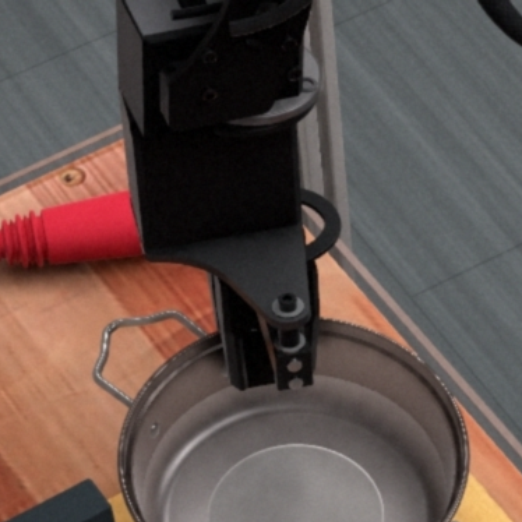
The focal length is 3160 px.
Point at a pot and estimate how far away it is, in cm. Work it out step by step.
Position in the image: (284, 511)
Endpoints: (117, 456), (470, 456)
Apparent span = 470 − 117 = 353 px
Real span ≈ 10.4 cm
Depth = focal length × real span / apparent span = 3160 × 10.4 / 353 = 93.1 cm
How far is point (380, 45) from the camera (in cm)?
218.8
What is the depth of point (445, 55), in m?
2.180
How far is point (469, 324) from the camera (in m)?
2.024
